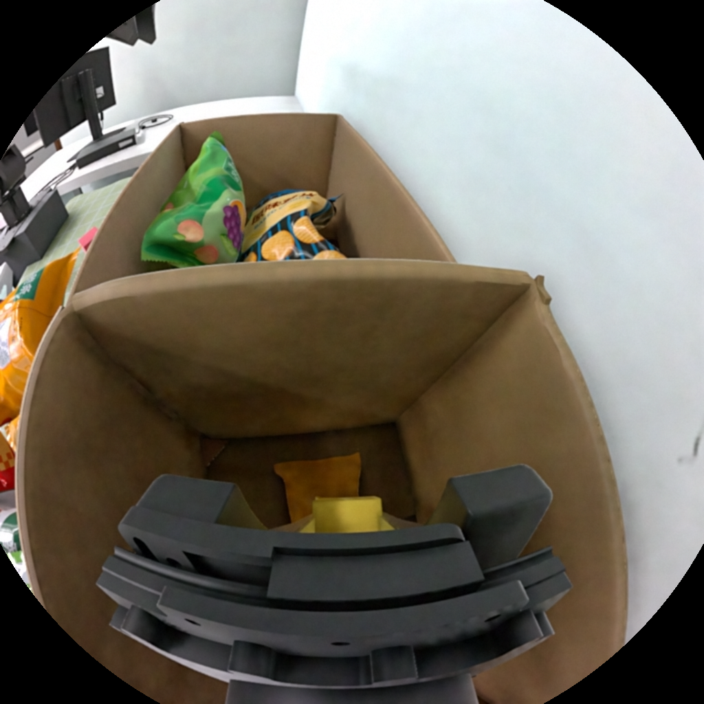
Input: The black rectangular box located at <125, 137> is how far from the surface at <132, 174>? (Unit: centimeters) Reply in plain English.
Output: 75.5 centimeters
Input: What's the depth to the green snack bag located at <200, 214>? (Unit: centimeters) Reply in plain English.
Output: About 17.8 centimeters from the camera.
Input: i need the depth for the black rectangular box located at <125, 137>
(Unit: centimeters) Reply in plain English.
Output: The camera is 39.1 centimeters from the black rectangular box located at <125, 137>.
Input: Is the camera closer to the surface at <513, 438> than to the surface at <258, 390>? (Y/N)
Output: Y
